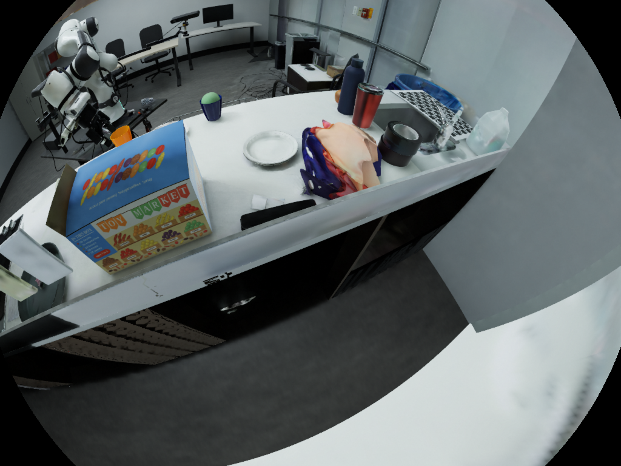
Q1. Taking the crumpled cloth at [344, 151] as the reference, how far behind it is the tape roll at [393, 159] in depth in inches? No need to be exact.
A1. 3

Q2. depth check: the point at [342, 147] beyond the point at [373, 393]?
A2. nope

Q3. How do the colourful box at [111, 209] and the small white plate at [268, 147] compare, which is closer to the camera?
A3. colourful box

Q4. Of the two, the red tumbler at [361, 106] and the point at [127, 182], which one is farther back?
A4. red tumbler at [361, 106]

